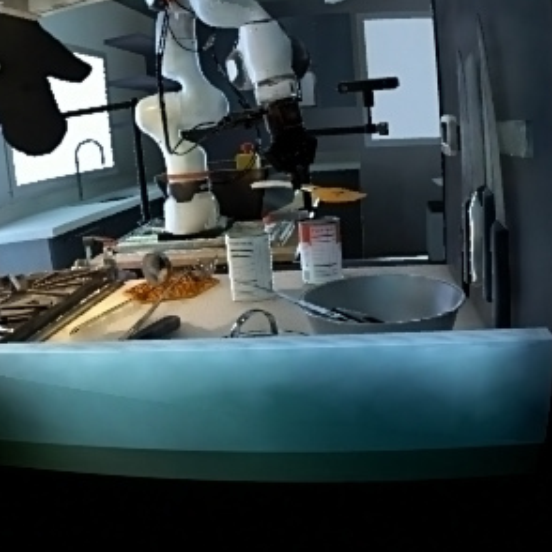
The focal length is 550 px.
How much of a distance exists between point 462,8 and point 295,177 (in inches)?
18.97

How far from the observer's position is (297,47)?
110.9 cm

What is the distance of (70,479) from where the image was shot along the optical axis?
52.5 cm

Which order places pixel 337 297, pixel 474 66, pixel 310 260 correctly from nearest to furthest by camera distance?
1. pixel 474 66
2. pixel 337 297
3. pixel 310 260

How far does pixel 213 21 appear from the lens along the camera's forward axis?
1.19 metres

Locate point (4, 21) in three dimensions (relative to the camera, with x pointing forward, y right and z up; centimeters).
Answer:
(72.7, -42.5, 40.2)

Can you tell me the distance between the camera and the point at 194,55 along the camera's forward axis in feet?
4.56

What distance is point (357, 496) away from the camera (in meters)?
0.47

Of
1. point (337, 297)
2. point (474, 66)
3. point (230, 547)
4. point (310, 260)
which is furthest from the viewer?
point (310, 260)

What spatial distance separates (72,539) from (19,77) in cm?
65.7

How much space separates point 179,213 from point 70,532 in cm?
102.9

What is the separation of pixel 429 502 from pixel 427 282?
1.012 ft

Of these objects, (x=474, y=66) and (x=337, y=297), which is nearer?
(x=474, y=66)

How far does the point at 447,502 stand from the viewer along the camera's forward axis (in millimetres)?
461

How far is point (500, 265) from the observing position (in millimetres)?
533

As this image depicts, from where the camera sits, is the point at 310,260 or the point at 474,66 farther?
the point at 310,260

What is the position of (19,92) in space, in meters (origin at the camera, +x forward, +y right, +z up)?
(0.754, -0.394, 0.286)

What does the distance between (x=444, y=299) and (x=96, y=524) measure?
1.614 ft

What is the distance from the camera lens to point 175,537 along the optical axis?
0.52 metres

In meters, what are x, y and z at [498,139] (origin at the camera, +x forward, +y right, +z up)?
(0.542, 0.235, 0.149)

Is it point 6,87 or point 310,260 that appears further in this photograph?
point 310,260

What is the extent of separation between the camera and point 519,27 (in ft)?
1.44

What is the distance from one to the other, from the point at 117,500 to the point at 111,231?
98.01 inches
